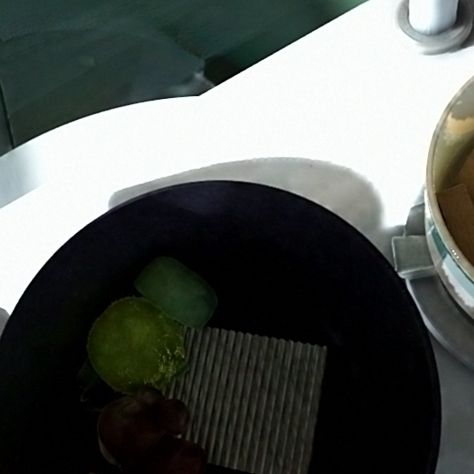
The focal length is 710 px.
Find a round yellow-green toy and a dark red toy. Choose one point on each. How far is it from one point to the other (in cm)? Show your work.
Round yellow-green toy: pixel (119, 341), depth ≈ 29.9 cm
Dark red toy: pixel (133, 442), depth ≈ 27.7 cm
Gap in the image plane ≈ 3.7 cm
Depth gap = 29.9 - 27.7 = 2.2 cm
Distance = √(gap in the image plane² + depth gap²) = √(3.7² + 2.2²) = 4.3 cm
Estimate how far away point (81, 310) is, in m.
0.318
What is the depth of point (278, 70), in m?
0.413
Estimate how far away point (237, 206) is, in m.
0.302
